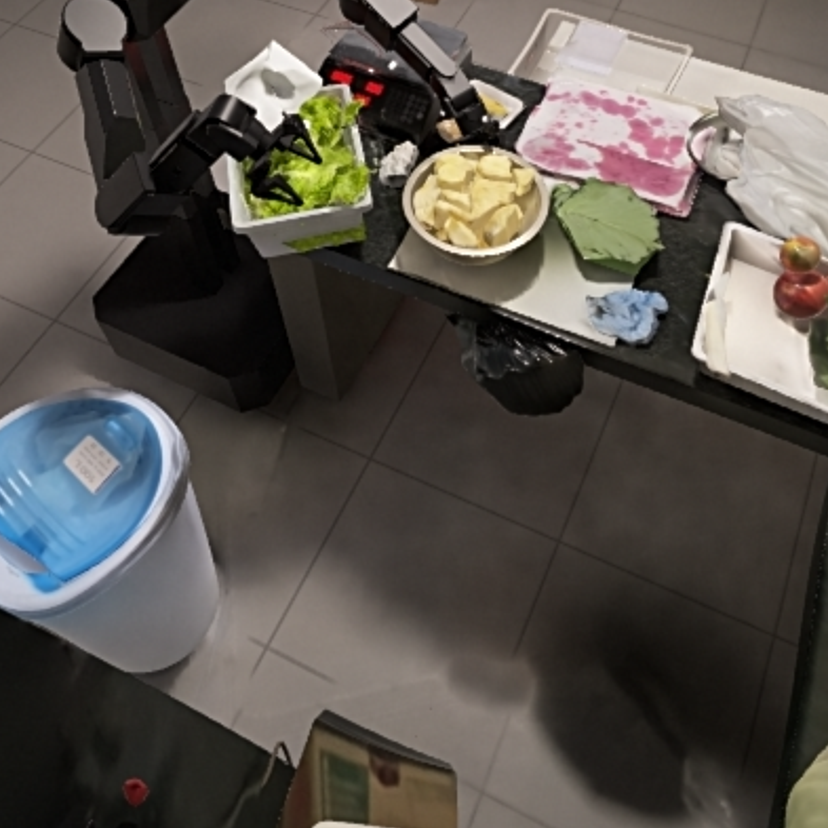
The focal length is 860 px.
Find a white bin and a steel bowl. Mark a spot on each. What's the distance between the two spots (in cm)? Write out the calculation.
White bin: pixel (70, 475), depth ≈ 175.1 cm
Steel bowl: pixel (534, 203), depth ≈ 179.3 cm
Gap across the image ≈ 110.4 cm
Depth gap = 179.3 - 175.1 = 4.2 cm
Distance = √(gap across the image² + depth gap²) = √(110.4² + 4.2²) = 110.5 cm
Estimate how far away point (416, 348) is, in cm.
281.3
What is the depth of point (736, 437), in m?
2.604
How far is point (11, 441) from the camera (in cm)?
179.5
